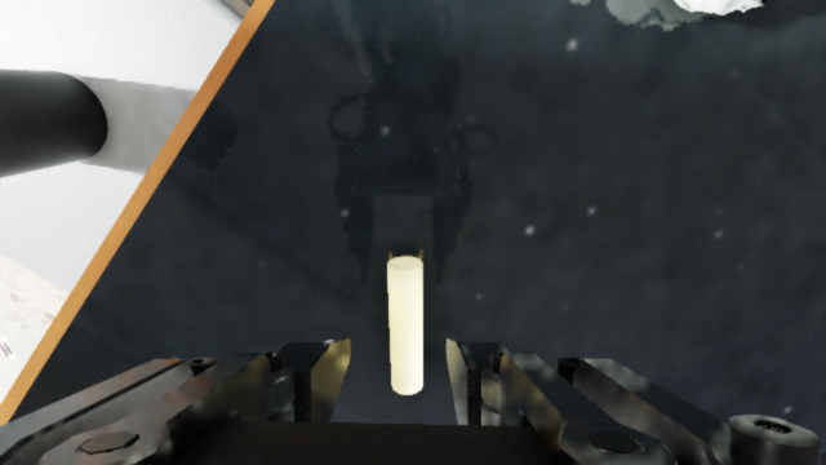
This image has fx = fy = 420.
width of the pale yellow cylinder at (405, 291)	1.4 cm
